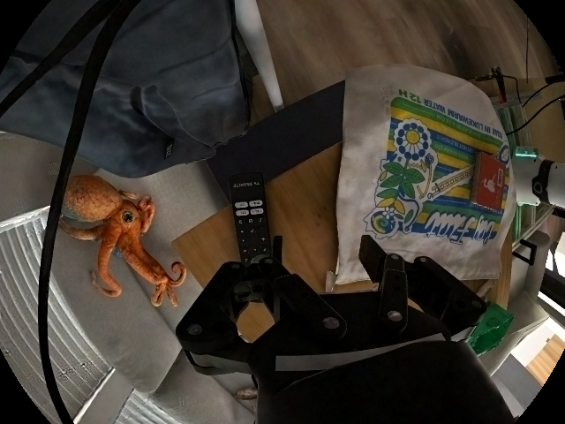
Depth reading at the remote control seen at (247, 189) in mm?
I'd estimate 222mm.
How far back from the lens is the small red board book seen at (493, 170) in mm?
196mm from the camera.
Work out how far pixel (175, 130) is from the camera's viewpoint. Answer in mm.
Maybe 306mm.
depth from camera for pixel (317, 255)
Answer in mm.
Roughly 252mm from the viewpoint.
which one is more distant pixel (160, 192) or pixel (511, 219)
Probably pixel (160, 192).
I wonder if pixel (213, 397) is further away from the camera than pixel (106, 123). Yes or no?
Yes.
How far from the camera would you say pixel (431, 56) is in mm?
The camera is 939mm from pixel (431, 56).
